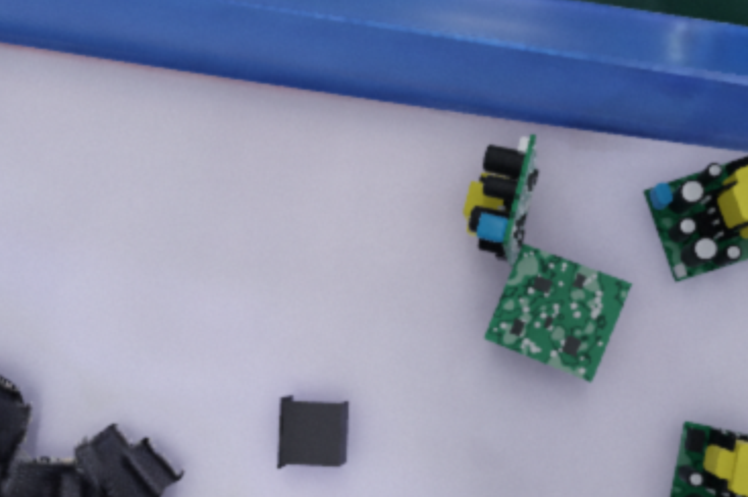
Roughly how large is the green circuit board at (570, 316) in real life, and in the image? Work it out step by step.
Physical size ≈ 3.5 cm
Edge pixels: (503, 289), (611, 333)
Size in the image = sqrt((611 - 503)^2 + (333 - 289)^2) = 117 px
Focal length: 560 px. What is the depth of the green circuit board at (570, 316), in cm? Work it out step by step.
Depth = focal length * physical size / size in the image = 560 * 3.5 / 117 = 16.8 cm
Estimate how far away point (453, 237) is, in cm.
19.3
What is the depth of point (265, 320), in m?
0.197
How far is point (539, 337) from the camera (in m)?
0.171
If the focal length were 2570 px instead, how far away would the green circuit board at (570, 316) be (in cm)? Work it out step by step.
Depth = focal length * physical size / size in the image = 2570 * 3.5 / 117 = 76.9 cm
